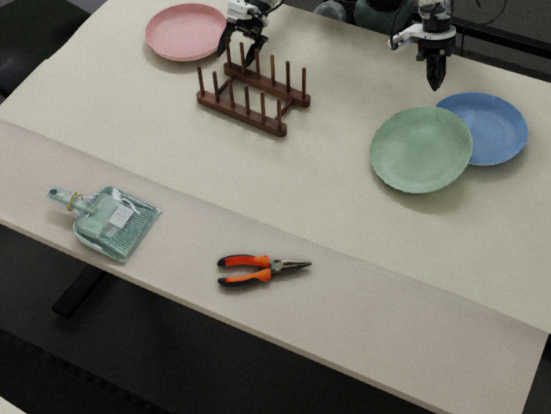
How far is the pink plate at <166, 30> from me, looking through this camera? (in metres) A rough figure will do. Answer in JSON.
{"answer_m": 1.6}
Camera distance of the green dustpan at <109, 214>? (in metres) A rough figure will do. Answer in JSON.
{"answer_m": 1.2}
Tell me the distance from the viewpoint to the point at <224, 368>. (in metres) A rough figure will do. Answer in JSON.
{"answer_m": 1.9}
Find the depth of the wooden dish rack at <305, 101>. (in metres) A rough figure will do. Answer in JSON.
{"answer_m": 1.4}
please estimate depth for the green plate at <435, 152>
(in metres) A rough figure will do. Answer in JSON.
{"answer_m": 1.3}
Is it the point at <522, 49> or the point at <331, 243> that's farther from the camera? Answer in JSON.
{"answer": "point at <522, 49>"}
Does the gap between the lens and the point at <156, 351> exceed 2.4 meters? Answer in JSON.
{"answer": false}
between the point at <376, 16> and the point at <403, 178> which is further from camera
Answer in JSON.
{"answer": "point at <376, 16>"}
